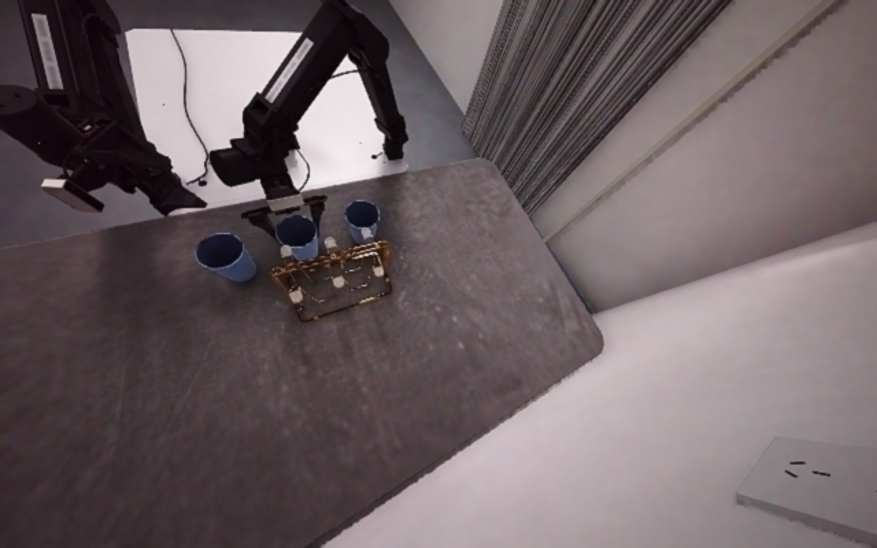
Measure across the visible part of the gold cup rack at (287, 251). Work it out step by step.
Physical size ≈ 23.7 cm
Edge pixels: (281, 289), (388, 253)
Apparent size = √((388 − 281)² + (289 − 253)²) = 113 px
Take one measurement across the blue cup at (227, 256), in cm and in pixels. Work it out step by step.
Physical size ≈ 8.6 cm
Edge pixels: (220, 273), (237, 235)
Apparent size = √((237 − 220)² + (273 − 235)²) = 42 px
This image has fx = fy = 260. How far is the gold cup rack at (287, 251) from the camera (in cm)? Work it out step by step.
Depth = focal length × physical size / apparent size = 260 × 23.7 / 113 = 54.5 cm
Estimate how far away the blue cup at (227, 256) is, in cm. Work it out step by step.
Depth = focal length × physical size / apparent size = 260 × 8.6 / 42 = 53.2 cm
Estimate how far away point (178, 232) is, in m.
0.631
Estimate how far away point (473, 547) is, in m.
0.307
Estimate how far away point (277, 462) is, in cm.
50.7
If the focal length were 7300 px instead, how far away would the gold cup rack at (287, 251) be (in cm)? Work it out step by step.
Depth = focal length × physical size / apparent size = 7300 × 23.7 / 113 = 1531.1 cm
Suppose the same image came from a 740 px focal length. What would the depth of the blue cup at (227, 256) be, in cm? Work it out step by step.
Depth = focal length × physical size / apparent size = 740 × 8.6 / 42 = 151.5 cm
